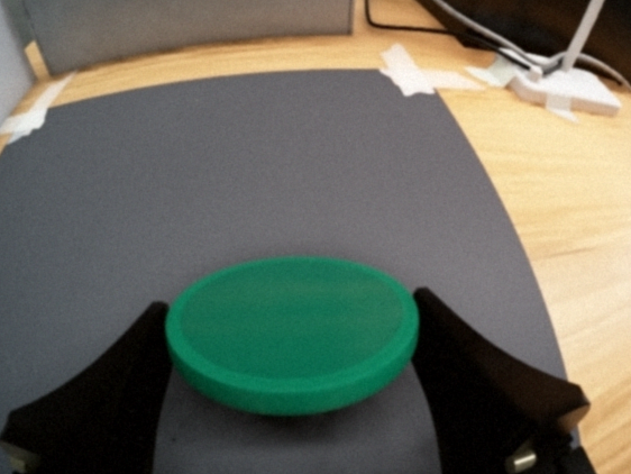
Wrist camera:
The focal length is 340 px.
Prompt: Looking at this photo, is pixel (x=75, y=156) or the green lid seen at (x=348, y=348) farther from where the picture was taken?
Response: I think pixel (x=75, y=156).

Prompt: i need the depth for pixel (x=295, y=184)
Response: Roughly 7.4 inches from the viewpoint.

Prompt: What's the distance from my viewpoint to pixel (x=47, y=413)?
Response: Looks like 2.0 inches.

Prompt: How far is pixel (x=487, y=374) from me, looking through this camera?
Response: Depth: 2.8 inches.

Prompt: Can you tell if pixel (x=304, y=400) is closer to the camera than pixel (x=517, y=220)? Answer yes or no.
Response: yes

Prompt: Depth of pixel (x=583, y=90) from the viewer?
Response: Approximately 10.1 inches.

